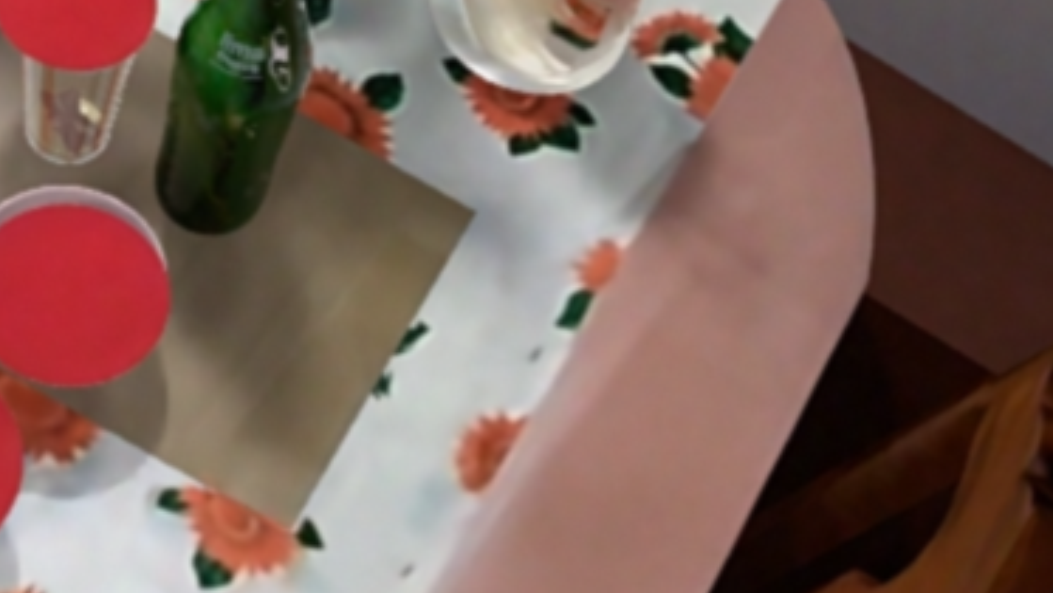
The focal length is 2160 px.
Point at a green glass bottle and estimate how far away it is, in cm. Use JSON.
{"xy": [241, 86], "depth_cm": 131.3}
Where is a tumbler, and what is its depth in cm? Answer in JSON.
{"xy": [71, 105], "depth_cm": 140.7}
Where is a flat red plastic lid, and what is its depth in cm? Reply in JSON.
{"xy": [57, 21], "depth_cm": 137.1}
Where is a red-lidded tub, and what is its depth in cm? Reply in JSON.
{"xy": [40, 264], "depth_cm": 136.6}
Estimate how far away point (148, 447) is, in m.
1.416
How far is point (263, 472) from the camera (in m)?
1.430
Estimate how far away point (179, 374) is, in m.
1.444
